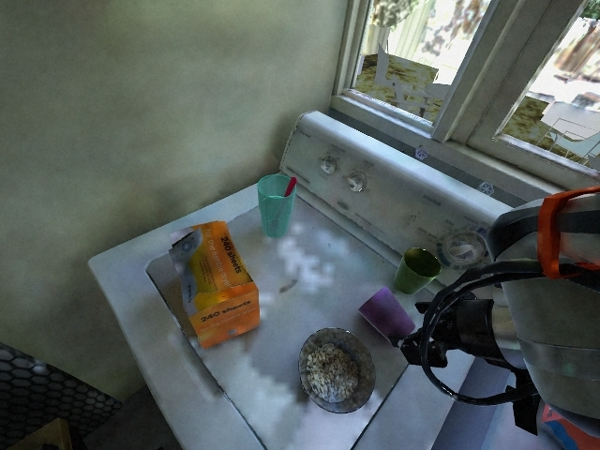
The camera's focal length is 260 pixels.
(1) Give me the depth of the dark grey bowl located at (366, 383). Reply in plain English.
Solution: The estimated depth of the dark grey bowl located at (366, 383) from the camera is 41.2 centimeters.
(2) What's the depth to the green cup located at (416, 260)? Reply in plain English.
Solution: From the lens, the green cup located at (416, 260) is about 57.9 centimeters away.
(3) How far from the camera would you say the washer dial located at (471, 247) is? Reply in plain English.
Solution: From the lens, the washer dial located at (471, 247) is about 52.4 centimeters away.
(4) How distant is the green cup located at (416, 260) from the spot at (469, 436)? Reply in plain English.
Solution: The segment joining the spot at (469, 436) and the green cup located at (416, 260) has a length of 33.2 centimeters.
